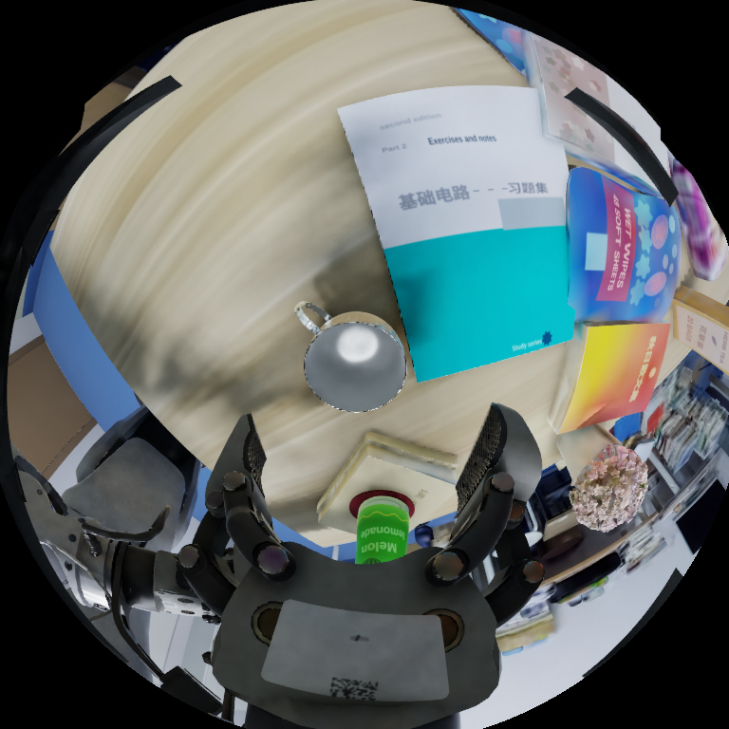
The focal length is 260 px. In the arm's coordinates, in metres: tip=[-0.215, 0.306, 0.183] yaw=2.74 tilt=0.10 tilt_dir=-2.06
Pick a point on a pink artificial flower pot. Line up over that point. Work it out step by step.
Pink artificial flower pot: pixel (606, 478)
Where the gripper would land: (369, 327)
Gap right in the image ≈ 0.294 m
Gap up in the image ≈ -0.134 m
Image right, in the arm's axes = (cos(yaw), sin(yaw)) = (cos(2.74), sin(2.74)) = (-0.920, 0.391)
Image up, in the arm's axes = (-sin(yaw), cos(yaw)) = (-0.391, -0.920)
Move = gap right × image right + gap up × image up = 0.294 × (-0.920, 0.391) + (-0.134) × (-0.391, -0.920) = (-0.218, 0.238) m
Target = tip + move = (-0.215, 0.306) + (-0.218, 0.238) = (-0.433, 0.544) m
Distance to move = √((-0.218)² + 0.238²) = 0.323 m
Lined up before the move (within 0.02 m)? 0.323 ≥ 0.02, so no
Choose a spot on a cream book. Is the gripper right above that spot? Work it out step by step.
Cream book: pixel (426, 481)
Where the gripper would land: (369, 327)
Gap right in the image ≈ 0.072 m
Gap up in the image ≈ -0.178 m
Image right, in the arm's axes = (cos(yaw), sin(yaw)) = (cos(2.74), sin(2.74)) = (-0.920, 0.391)
Image up, in the arm's axes = (-sin(yaw), cos(yaw)) = (-0.391, -0.920)
Move = gap right × image right + gap up × image up = 0.072 × (-0.920, 0.391) + (-0.178) × (-0.391, -0.920) = (0.003, 0.192) m
Target = tip + move = (-0.215, 0.306) + (0.003, 0.192) = (-0.212, 0.498) m
Distance to move = √(0.003² + 0.192²) = 0.192 m
Lined up (within 0.02 m)? 0.192 ≥ 0.02, so no
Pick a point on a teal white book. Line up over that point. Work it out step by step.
Teal white book: pixel (449, 202)
Where the gripper would land: (369, 327)
Gap right in the image ≈ 0.062 m
Gap up in the image ≈ 0.114 m
Image right, in the arm's axes = (cos(yaw), sin(yaw)) = (cos(2.74), sin(2.74)) = (-0.920, 0.391)
Image up, in the arm's axes = (-sin(yaw), cos(yaw)) = (-0.391, -0.920)
Move = gap right × image right + gap up × image up = 0.062 × (-0.920, 0.391) + 0.114 × (-0.391, -0.920) = (-0.102, -0.081) m
Target = tip + move = (-0.215, 0.306) + (-0.102, -0.081) = (-0.317, 0.225) m
Distance to move = √((-0.102)² + (-0.081)²) = 0.130 m
Lined up before the move (within 0.02 m)? 0.130 ≥ 0.02, so no
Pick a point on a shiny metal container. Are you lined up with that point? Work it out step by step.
Shiny metal container: pixel (366, 380)
Where the gripper would land: (369, 327)
Gap right in the image ≈ -0.002 m
Gap up in the image ≈ -0.049 m
Image right, in the arm's axes = (cos(yaw), sin(yaw)) = (cos(2.74), sin(2.74)) = (-0.920, 0.391)
Image up, in the arm's axes = (-sin(yaw), cos(yaw)) = (-0.391, -0.920)
Move = gap right × image right + gap up × image up = -0.002 × (-0.920, 0.391) + (-0.049) × (-0.391, -0.920) = (0.021, 0.044) m
Target = tip + move = (-0.215, 0.306) + (0.021, 0.044) = (-0.194, 0.350) m
Distance to move = √(0.021² + 0.044²) = 0.049 m
Lined up (within 0.02 m)? 0.049 ≥ 0.02, so no
